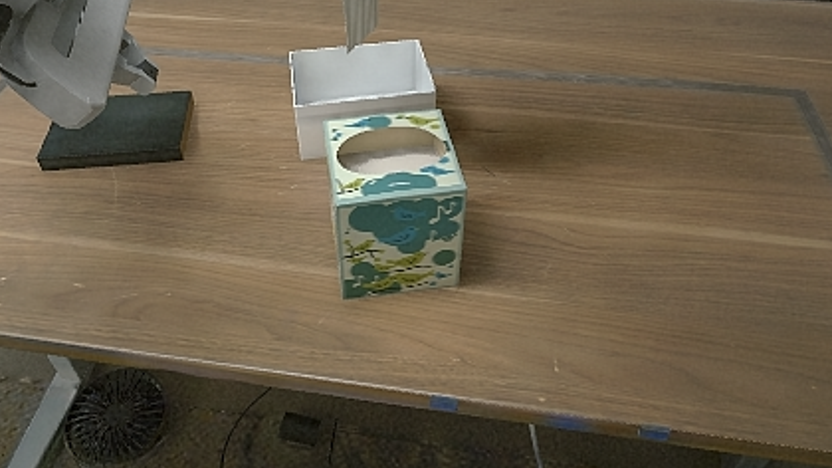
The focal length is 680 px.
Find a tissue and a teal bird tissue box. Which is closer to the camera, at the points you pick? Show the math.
Tissue: pixel (365, 4), depth ≈ 64.3 cm
Teal bird tissue box: pixel (387, 221), depth ≈ 57.3 cm
Compare the depths: 57.3 < 64.3
Answer: teal bird tissue box
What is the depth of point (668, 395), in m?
0.558
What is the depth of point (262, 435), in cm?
144.4
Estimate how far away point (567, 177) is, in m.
0.756
